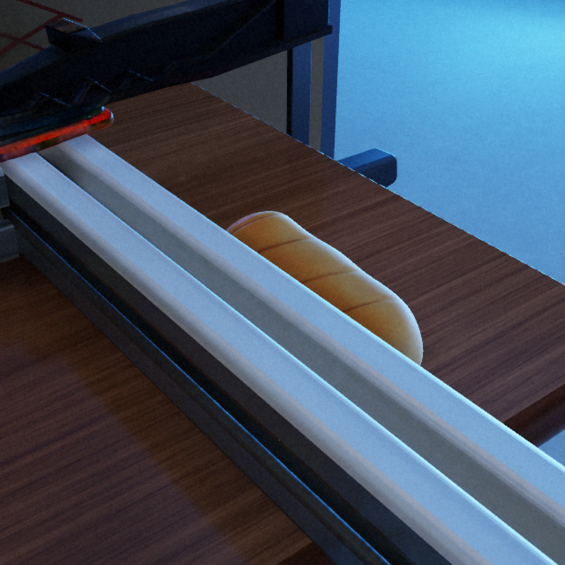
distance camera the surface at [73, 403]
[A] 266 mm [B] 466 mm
[A]
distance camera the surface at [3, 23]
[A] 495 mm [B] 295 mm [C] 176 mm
[A]
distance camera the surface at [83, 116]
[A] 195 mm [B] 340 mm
[B]
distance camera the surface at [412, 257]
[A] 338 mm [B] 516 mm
[A]
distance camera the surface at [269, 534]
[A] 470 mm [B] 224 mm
[B]
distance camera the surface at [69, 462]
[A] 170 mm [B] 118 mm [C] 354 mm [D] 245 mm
[D]
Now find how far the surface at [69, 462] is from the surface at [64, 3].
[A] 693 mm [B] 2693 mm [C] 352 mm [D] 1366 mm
[C]
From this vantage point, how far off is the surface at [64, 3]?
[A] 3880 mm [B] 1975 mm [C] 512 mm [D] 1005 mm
[C]
